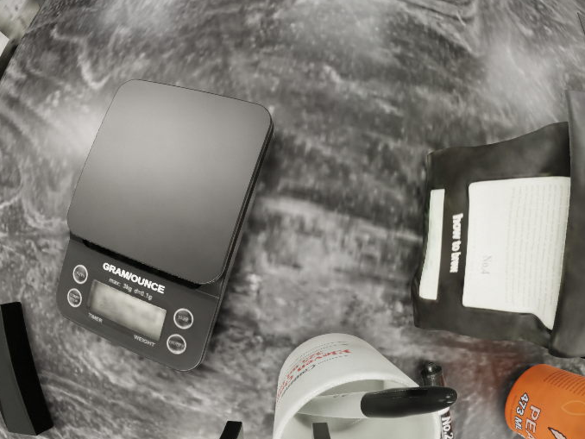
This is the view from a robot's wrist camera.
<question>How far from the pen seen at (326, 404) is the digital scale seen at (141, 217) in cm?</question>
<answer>Roughly 16.3 centimetres.</answer>
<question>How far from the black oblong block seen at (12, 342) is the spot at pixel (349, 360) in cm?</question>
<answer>Roughly 26.9 centimetres.</answer>
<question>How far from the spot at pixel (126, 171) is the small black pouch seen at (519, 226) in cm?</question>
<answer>Roughly 25.6 centimetres.</answer>
